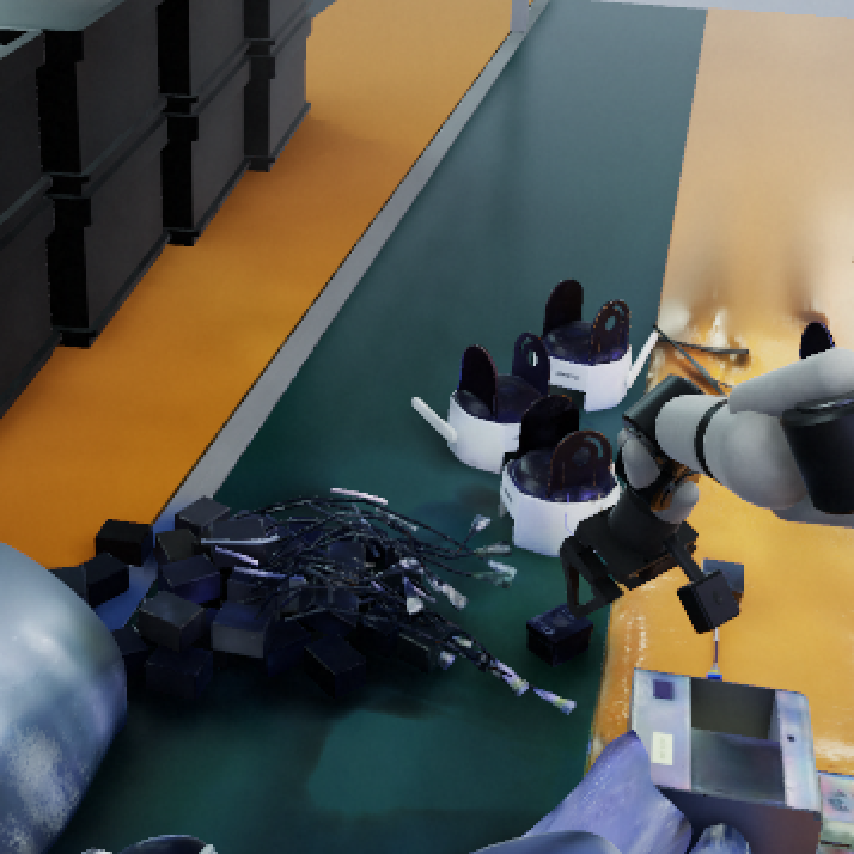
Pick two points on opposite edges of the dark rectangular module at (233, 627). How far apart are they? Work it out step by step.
True span ≈ 5.9 cm
Opposite edges: (210, 623), (274, 635)
Apparent span = √((274 - 210)² + (635 - 623)²) = 65 px
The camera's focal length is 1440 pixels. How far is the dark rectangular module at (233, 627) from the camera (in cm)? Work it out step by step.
Distance = focal length · true span / apparent span = 1440 · 5.9 / 65 = 130.7 cm
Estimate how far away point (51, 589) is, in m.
1.273
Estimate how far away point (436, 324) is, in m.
2.079
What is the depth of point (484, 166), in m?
2.762
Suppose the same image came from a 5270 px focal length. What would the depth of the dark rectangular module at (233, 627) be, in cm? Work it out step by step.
Distance = focal length · true span / apparent span = 5270 · 5.9 / 65 = 478.4 cm
